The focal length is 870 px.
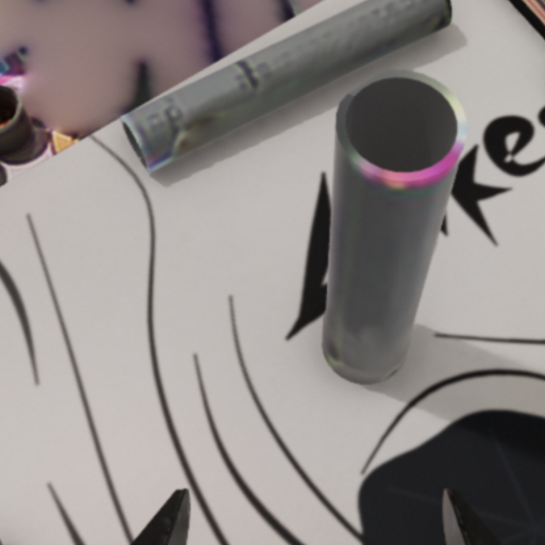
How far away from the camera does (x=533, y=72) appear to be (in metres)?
0.324

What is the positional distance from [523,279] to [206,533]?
0.432 feet

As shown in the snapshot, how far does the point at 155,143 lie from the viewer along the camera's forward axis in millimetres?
294

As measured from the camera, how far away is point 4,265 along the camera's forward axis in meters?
0.294

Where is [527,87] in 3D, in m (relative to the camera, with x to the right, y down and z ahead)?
(0.094, -0.068, 0.322)

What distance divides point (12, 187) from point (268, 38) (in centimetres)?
10.8

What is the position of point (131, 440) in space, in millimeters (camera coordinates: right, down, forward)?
(-43, 52, 269)

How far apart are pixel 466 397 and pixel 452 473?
0.025m

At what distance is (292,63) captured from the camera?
30.3cm

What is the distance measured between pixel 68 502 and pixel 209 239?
9.6 cm

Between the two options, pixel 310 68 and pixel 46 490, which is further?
pixel 310 68

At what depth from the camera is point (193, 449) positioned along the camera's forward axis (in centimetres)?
26.7

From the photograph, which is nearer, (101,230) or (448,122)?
(448,122)

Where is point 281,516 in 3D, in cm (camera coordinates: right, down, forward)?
(0.3, 7.3, 25.8)

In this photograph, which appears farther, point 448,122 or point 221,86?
point 221,86

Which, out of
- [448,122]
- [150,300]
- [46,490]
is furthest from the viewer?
[150,300]

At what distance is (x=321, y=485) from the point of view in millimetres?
262

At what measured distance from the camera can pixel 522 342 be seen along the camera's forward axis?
28.0 cm

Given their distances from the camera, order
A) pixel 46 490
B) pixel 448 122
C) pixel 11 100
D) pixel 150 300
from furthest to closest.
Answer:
pixel 11 100 > pixel 150 300 > pixel 46 490 > pixel 448 122

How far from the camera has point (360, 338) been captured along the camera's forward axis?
9.60 inches

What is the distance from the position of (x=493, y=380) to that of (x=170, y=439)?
0.339 feet

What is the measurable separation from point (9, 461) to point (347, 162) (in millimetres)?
154

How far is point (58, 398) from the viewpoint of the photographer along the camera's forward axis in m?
0.275
